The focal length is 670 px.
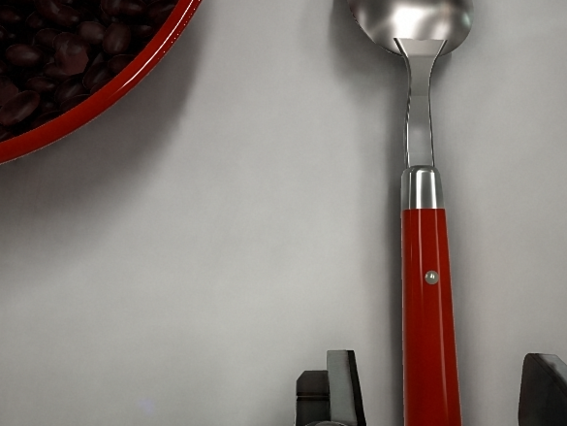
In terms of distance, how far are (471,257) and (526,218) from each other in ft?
0.073

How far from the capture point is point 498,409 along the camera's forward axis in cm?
20.5

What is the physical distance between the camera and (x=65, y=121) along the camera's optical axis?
16.5 cm

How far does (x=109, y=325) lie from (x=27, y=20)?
0.099m

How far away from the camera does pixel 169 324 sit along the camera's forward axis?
0.696 ft

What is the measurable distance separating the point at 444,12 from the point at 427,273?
81 mm

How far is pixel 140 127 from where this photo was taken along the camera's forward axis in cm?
22.6

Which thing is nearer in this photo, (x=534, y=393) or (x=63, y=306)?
(x=534, y=393)

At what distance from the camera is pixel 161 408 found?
207 mm

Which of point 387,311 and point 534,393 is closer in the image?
point 534,393

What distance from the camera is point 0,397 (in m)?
0.209

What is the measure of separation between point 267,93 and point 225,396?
100 millimetres

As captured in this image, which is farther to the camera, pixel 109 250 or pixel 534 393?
pixel 109 250

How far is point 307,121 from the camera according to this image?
0.738 feet

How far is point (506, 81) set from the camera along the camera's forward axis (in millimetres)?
226

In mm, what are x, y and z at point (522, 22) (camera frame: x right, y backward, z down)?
(82, -231, -65)

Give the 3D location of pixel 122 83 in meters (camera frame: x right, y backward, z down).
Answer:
(-0.040, -0.167, -0.032)

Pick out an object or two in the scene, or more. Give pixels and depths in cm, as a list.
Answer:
- bean (60, 55): 20.1 cm
- spoon (416, 18): 20.6 cm
